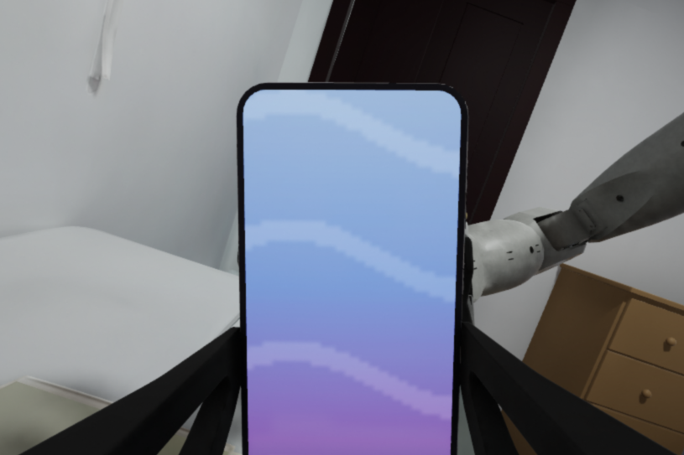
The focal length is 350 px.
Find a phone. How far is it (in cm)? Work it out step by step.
Position in the image: (357, 177)
Edges: (239, 277), (463, 277)
Apparent size = 463 − 239 = 224 px
Real size ≈ 6.8 cm
Depth = focal length × real size ÷ apparent size = 350 × 6.8 ÷ 224 = 10.6 cm
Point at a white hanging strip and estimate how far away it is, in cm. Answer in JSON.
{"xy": [112, 31], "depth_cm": 62.3}
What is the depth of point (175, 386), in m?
0.075
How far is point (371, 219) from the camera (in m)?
0.104
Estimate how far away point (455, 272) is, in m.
0.105
